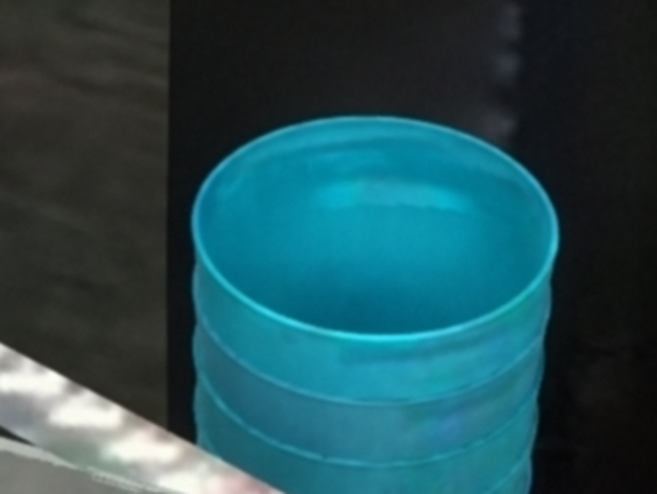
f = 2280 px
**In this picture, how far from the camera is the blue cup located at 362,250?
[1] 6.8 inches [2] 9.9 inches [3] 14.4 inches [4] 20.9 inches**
4

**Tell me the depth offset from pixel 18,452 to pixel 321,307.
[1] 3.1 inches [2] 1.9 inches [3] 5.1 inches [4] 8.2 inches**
3

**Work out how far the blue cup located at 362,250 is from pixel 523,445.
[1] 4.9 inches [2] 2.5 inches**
2

